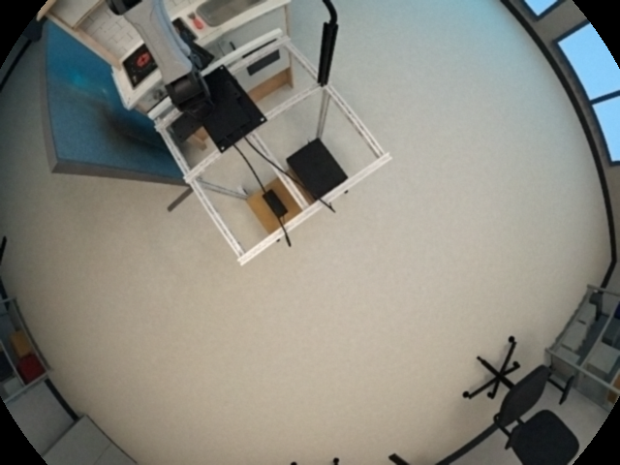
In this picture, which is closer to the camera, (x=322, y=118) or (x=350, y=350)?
(x=322, y=118)

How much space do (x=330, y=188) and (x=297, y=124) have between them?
21.71 inches

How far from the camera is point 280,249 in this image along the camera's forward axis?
4.219 feet

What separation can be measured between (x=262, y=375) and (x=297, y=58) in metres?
1.628

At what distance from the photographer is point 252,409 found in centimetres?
135.9

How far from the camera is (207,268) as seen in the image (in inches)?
50.54

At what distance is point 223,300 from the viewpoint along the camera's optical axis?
1298 mm

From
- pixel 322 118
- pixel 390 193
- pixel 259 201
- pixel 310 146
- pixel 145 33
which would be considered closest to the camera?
pixel 145 33

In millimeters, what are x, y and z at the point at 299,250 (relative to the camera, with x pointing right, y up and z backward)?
(-54, -96, -1289)

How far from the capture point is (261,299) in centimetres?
130.3

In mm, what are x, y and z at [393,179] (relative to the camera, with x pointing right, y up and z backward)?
(469, 296, -1275)

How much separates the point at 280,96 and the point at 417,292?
140.1 cm

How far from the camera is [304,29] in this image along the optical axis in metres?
1.193

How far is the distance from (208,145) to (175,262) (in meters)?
0.706

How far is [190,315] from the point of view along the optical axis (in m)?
1.300

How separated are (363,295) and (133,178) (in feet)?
4.148

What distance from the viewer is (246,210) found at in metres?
1.267

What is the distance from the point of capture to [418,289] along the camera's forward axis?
132.3 cm

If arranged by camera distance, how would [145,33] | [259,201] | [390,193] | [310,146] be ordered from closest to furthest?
[145,33] → [310,146] → [259,201] → [390,193]

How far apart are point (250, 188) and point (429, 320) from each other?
1.347 meters

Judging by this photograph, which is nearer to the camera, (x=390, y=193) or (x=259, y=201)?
(x=259, y=201)

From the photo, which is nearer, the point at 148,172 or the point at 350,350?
the point at 148,172

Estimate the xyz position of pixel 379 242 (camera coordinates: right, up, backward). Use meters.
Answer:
(0.383, -0.056, -1.297)
